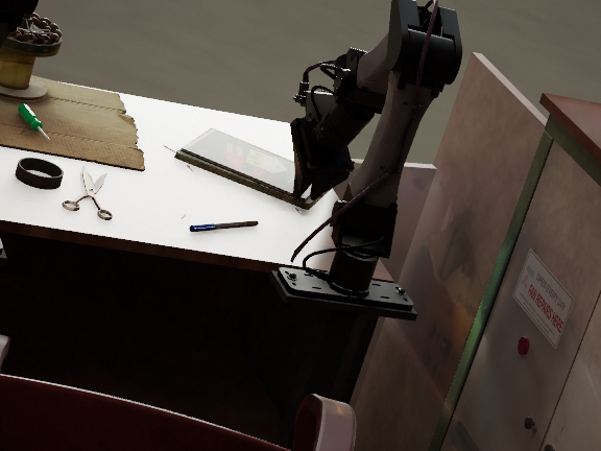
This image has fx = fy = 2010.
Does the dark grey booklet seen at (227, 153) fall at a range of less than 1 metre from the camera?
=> no
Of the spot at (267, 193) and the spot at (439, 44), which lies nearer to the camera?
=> spot at (439, 44)
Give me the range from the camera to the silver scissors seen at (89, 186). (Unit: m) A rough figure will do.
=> 3.0
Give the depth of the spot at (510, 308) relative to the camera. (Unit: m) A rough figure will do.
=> 3.5
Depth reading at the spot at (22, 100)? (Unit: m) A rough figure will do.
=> 3.3
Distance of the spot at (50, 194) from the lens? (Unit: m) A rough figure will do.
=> 3.0
